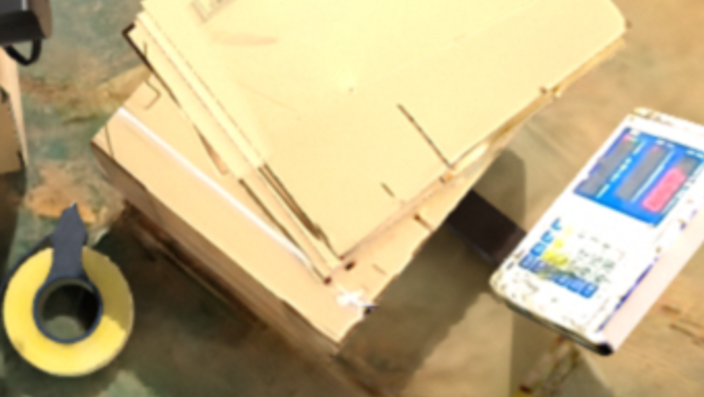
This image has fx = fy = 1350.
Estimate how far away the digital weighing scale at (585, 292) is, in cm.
130.1
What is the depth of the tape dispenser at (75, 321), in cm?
153.6
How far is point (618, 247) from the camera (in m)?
1.21
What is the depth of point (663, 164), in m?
1.25
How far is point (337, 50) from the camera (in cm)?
138.4
